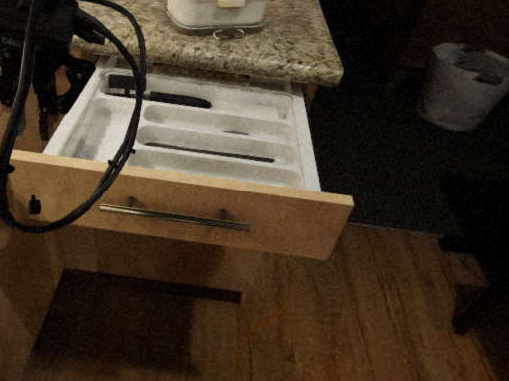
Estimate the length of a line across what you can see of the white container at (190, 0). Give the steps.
Real size ≈ 18.8 cm
Opposite edges: (167, 0), (267, 0)
Size in pixels = 267 − 167 = 100 px
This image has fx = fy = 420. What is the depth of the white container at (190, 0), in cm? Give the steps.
Distance from the camera = focal length × real size ÷ size in pixels = 420 × 18.8 ÷ 100 = 79.0 cm
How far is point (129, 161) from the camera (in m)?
0.643
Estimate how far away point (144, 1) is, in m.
0.904
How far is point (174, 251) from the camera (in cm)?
119.1
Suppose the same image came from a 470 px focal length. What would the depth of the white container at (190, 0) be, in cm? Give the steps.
Distance from the camera = focal length × real size ÷ size in pixels = 470 × 18.8 ÷ 100 = 88.4 cm
